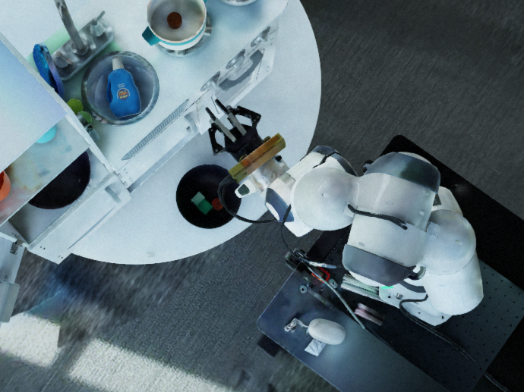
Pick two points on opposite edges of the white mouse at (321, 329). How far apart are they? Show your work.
Physical size ≈ 12.9 cm
Endpoints: (292, 320), (344, 337)
Size in pixels = √((344 − 292)² + (337 − 320)²) = 55 px
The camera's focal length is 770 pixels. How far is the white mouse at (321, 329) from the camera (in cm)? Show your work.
Distance = focal length × physical size ÷ size in pixels = 770 × 12.9 ÷ 55 = 180.6 cm
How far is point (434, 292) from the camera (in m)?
1.45
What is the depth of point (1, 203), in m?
1.45
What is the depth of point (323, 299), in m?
1.86
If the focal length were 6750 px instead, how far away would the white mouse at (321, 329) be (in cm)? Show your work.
Distance = focal length × physical size ÷ size in pixels = 6750 × 12.9 ÷ 55 = 1583.2 cm
